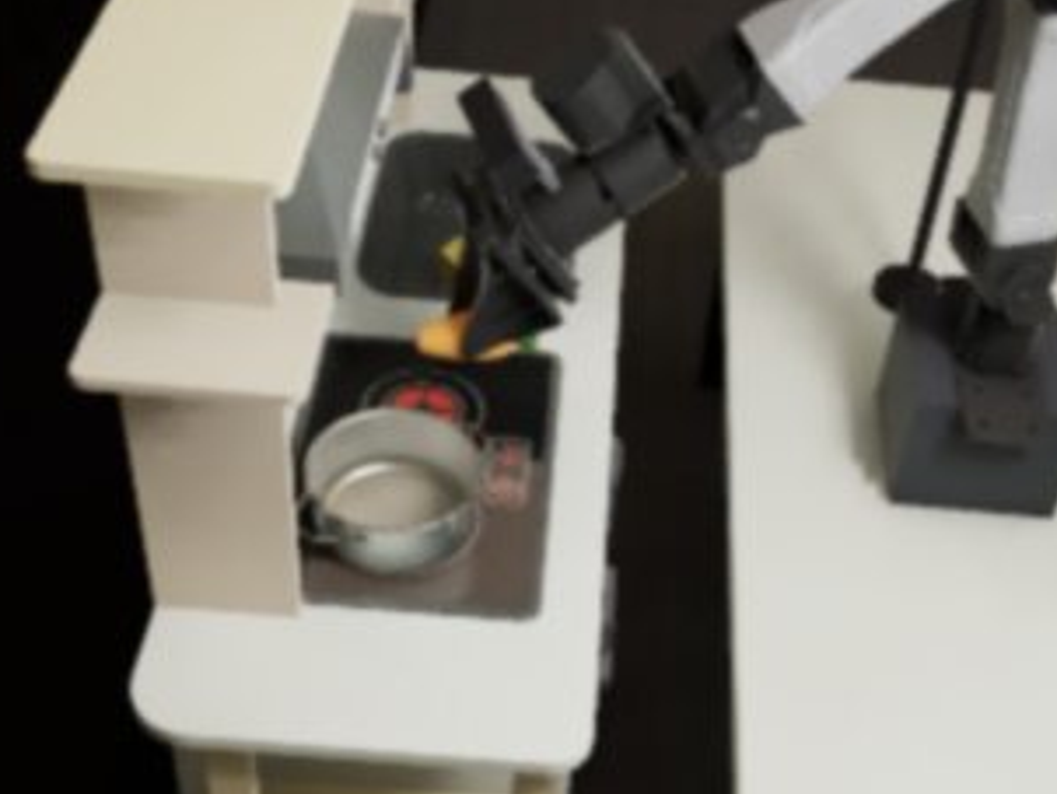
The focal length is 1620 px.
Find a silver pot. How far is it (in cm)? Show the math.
Location: (414, 477)
Endpoints: (304, 466), (471, 508)
Size in pixels = √((471 - 304)² + (508 - 466)²) = 172 px
True size ≈ 11.9 cm
Depth = focal length · true size / size in pixels = 1620 · 11.9 / 172 = 112.1 cm
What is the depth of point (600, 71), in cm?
103.1
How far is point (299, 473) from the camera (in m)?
1.16
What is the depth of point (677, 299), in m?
2.24
